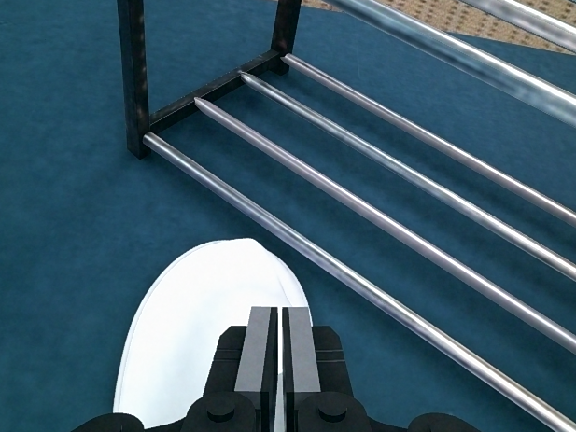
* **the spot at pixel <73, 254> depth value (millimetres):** 324
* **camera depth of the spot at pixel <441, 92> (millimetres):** 521
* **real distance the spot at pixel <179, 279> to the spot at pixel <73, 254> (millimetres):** 74
